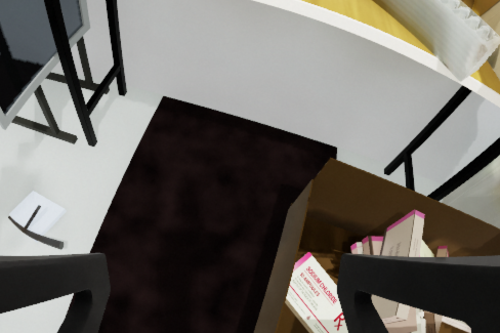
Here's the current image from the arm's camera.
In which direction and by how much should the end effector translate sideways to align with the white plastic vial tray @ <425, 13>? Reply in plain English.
Relative to the jaws, the side-to-side position of the white plastic vial tray @ <425, 13> is 257 mm to the right.

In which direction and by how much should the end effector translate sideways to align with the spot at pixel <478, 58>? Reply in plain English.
Relative to the jaws, the side-to-side position of the spot at pixel <478, 58> is 304 mm to the right.

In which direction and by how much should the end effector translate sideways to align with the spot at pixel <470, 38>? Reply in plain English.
Relative to the jaws, the side-to-side position of the spot at pixel <470, 38> is 292 mm to the right.

